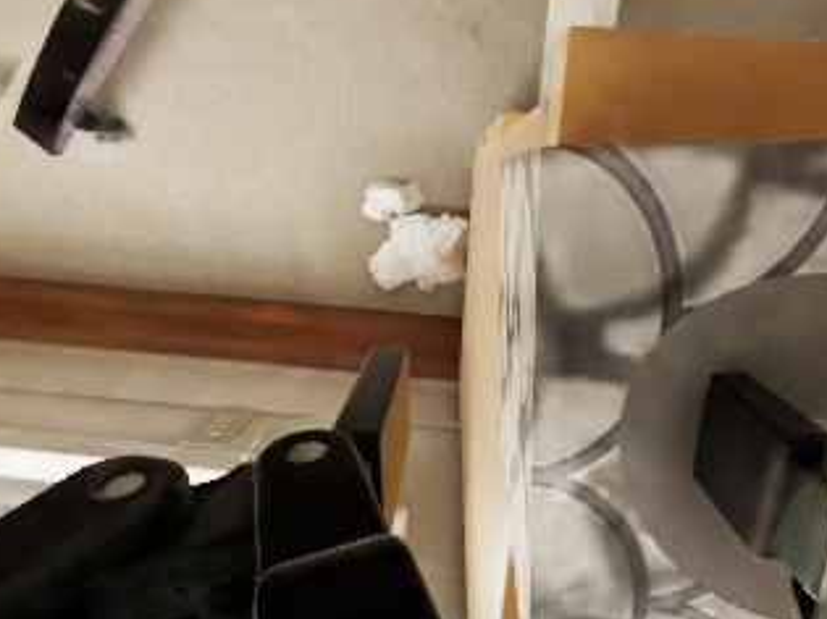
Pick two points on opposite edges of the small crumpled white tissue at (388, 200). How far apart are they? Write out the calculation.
Physical size ≈ 10.8 cm
Opposite edges: (367, 200), (424, 200)
Size in pixels = 424 - 367 = 57 px
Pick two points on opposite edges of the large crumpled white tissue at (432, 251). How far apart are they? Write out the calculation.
Physical size ≈ 16.7 cm
Opposite edges: (378, 251), (464, 251)
Size in pixels = 464 - 378 = 86 px
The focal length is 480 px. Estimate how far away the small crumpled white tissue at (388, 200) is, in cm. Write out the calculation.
Depth = focal length × physical size / size in pixels = 480 × 10.8 / 57 = 90.9 cm
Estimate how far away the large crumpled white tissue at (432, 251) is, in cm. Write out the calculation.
Depth = focal length × physical size / size in pixels = 480 × 16.7 / 86 = 93.2 cm
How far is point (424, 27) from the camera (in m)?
0.841
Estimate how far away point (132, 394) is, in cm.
89.6
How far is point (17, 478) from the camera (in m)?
0.540
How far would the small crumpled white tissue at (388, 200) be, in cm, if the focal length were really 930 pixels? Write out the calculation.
Depth = focal length × physical size / size in pixels = 930 × 10.8 / 57 = 176.2 cm
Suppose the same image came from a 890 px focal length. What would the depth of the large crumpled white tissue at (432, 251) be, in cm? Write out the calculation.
Depth = focal length × physical size / size in pixels = 890 × 16.7 / 86 = 172.8 cm
